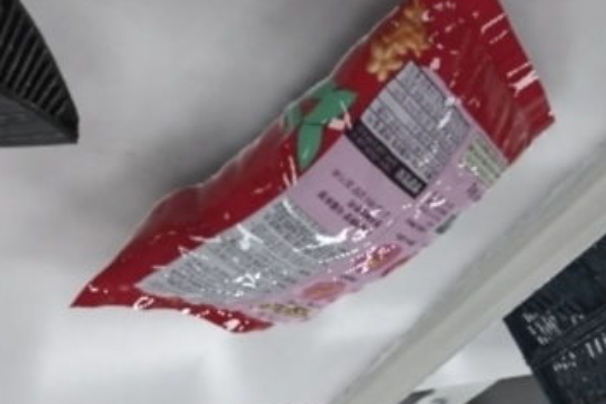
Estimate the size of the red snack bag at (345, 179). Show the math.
Physical size ~ 22.8 cm
Opposite edges: (186, 313), (517, 37)
Apparent size = sqrt((517 - 186)**2 + (313 - 37)**2) = 431 px
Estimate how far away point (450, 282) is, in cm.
53.2
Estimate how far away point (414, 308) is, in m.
0.554
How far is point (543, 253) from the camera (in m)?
0.466
